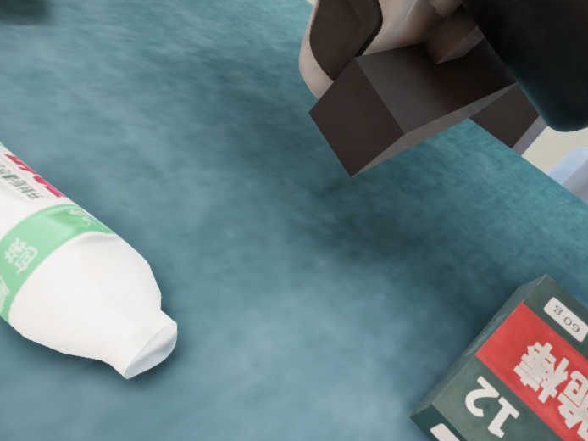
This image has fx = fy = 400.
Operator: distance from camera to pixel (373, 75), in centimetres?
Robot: About 10.9 cm.
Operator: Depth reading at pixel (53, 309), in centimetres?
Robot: About 10.7 cm.
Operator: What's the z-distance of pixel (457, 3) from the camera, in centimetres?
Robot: About 11.7 cm.
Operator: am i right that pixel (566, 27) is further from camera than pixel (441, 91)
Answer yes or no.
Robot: No.
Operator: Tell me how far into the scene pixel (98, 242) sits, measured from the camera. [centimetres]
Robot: About 11.8 cm.
